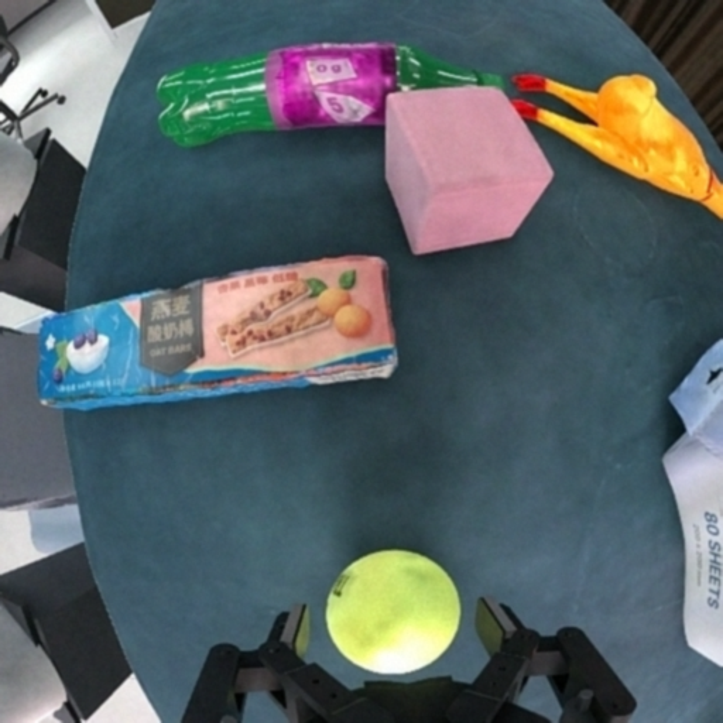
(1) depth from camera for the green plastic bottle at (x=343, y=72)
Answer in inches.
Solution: 6.7 inches
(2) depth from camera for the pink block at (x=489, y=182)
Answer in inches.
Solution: 5.7 inches
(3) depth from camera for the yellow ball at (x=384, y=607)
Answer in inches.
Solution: 5.0 inches
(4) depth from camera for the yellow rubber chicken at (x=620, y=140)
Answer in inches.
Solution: 7.5 inches
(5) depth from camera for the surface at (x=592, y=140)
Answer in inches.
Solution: 8.0 inches
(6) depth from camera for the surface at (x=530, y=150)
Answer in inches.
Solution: 5.7 inches
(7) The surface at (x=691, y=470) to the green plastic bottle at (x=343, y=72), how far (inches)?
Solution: 13.3 inches
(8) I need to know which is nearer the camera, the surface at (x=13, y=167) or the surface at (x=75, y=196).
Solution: The surface at (x=13, y=167)
